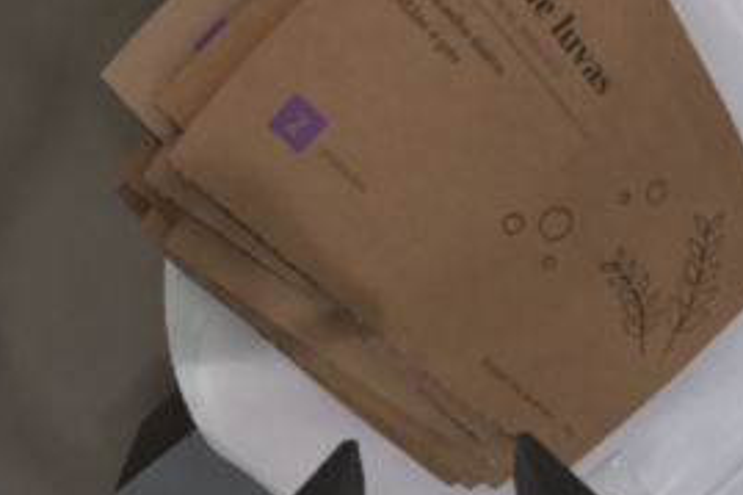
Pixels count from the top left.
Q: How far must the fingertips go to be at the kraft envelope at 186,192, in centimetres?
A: Around 9.3 cm to the kraft envelope at 186,192.
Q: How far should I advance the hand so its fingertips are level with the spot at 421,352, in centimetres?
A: 4.9 cm in the pointing direction.
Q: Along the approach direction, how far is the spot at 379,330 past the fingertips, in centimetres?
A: The spot at 379,330 is 4.8 cm ahead.
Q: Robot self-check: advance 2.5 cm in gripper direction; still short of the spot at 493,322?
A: yes
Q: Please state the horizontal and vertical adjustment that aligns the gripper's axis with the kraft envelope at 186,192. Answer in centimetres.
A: It's 6.6 cm to the left and 4.9 cm up in the gripper's frame.
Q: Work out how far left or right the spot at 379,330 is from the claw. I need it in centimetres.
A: Something like 1.6 cm to the left.
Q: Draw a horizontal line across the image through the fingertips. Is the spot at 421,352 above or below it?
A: The spot at 421,352 appears above the fingertips in the image.
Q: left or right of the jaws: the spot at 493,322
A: Right, as far as I can tell.
